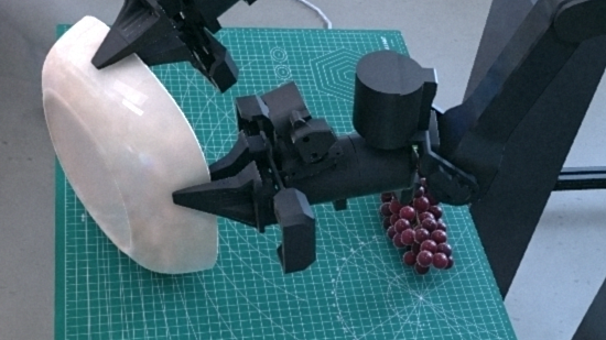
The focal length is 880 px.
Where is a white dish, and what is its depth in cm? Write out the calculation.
Position in the image: (141, 150)
Endpoints: (55, 43), (206, 269)
Size in the image = √((206 − 55)² + (269 − 43)²) = 272 px
Actual size ≈ 23.7 cm
Distance from the camera = focal length × actual size ÷ size in the image = 880 × 23.7 ÷ 272 = 76.7 cm
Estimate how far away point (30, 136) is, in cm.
196.1
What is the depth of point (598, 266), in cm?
205.1
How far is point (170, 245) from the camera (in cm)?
78.4
